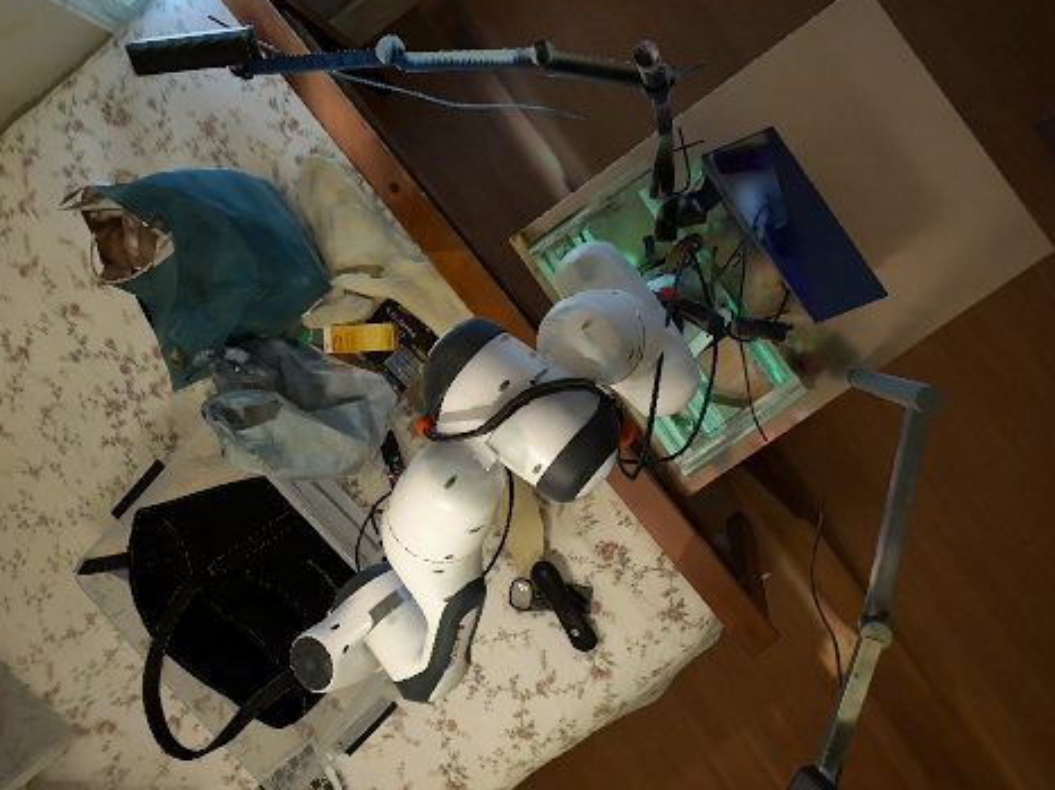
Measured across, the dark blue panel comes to 0.11 meters.
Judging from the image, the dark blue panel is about 0.30 meters long.
